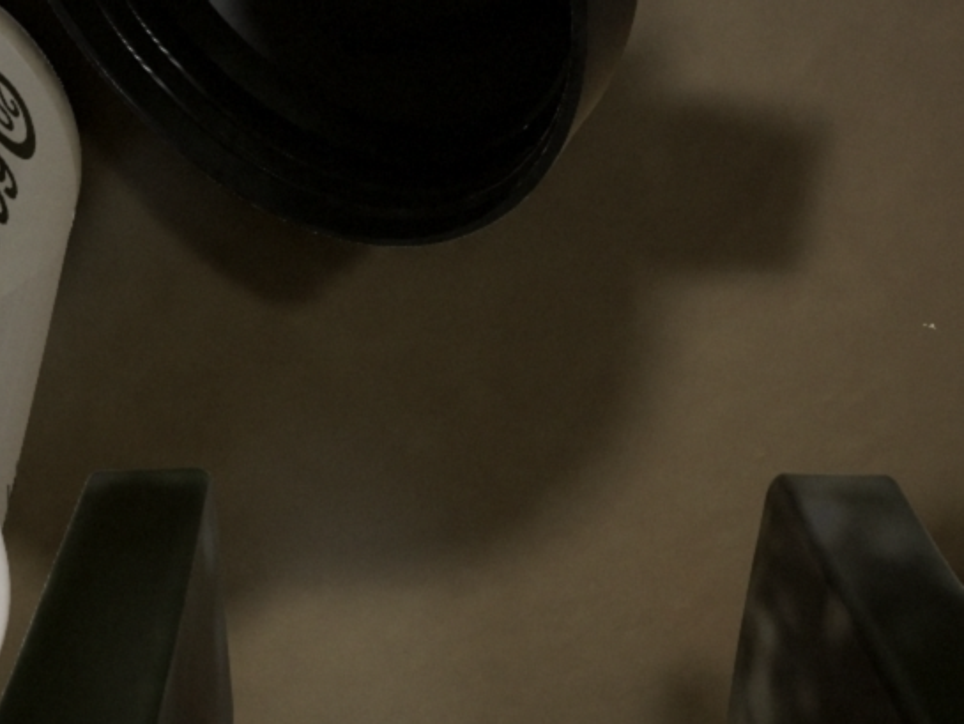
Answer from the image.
The approach-axis offset between the TCP and the point at (692, 379) is 175 mm.
Measured along the approach axis, the fingertips are short of the point at (290, 383) by 172 mm.
Seen from the wrist camera, the point at (692, 379) is offset from the fingertips by 59 mm to the right.
